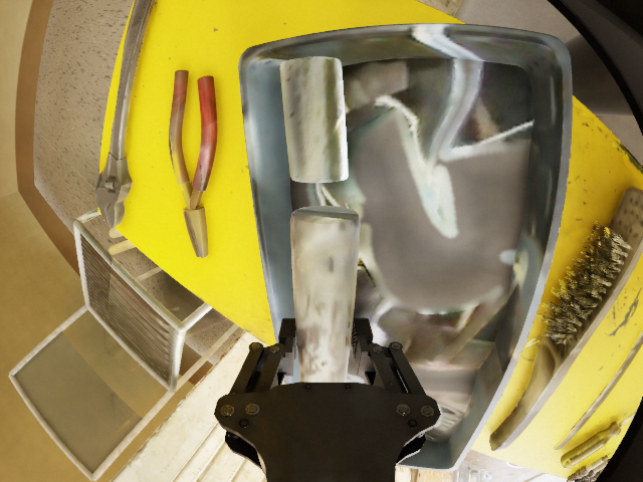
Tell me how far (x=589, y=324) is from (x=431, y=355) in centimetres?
13.6

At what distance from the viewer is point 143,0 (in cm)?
20.9

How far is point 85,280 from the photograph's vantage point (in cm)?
72.4

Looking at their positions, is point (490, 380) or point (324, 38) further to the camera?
point (490, 380)

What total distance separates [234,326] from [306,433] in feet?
3.654

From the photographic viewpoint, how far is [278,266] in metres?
0.184

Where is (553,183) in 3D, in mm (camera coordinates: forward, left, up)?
(107, -108, 27)

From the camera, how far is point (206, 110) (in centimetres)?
23.4

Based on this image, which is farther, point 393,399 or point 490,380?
point 490,380

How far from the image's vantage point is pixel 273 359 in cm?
13.2

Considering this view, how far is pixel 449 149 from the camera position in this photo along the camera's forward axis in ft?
0.436

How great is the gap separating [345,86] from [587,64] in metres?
0.344

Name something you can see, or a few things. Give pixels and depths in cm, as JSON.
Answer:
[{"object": "wire brush", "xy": [598, 277], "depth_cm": 15.3}, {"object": "pale mottled cylinder", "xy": [314, 260], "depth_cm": 13.0}, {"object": "metal frame chair", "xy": [59, 394], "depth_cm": 56.1}, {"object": "long metal strip", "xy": [608, 388], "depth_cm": 20.1}, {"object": "screwdriver", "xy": [571, 458], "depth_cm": 22.8}, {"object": "grey adjustable wrench", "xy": [111, 190], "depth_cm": 31.4}]

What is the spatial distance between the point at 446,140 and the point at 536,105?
0.053 meters

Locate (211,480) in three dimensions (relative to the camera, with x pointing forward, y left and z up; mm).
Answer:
(529, 274, -598)

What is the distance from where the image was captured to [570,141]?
3.72 inches

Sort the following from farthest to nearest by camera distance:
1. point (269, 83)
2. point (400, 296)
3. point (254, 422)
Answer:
1. point (400, 296)
2. point (269, 83)
3. point (254, 422)

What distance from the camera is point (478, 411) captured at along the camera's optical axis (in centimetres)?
17.6
